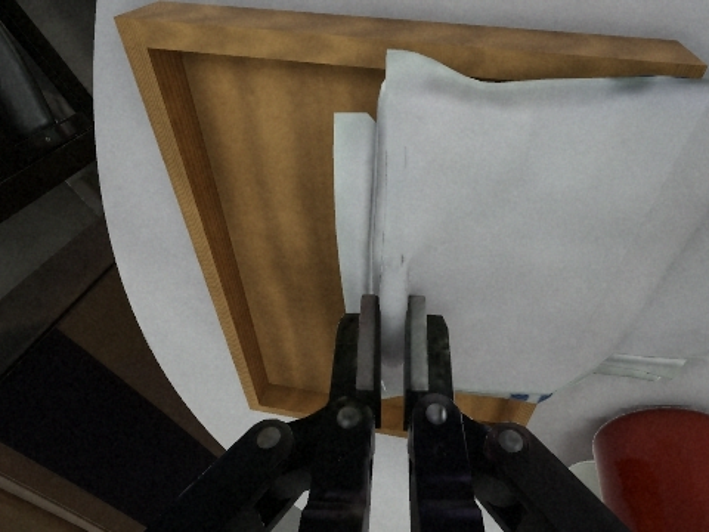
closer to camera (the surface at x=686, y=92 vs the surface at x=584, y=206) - The surface at x=686, y=92
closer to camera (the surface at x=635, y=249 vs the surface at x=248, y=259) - The surface at x=635, y=249
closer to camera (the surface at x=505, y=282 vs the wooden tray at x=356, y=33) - The wooden tray at x=356, y=33
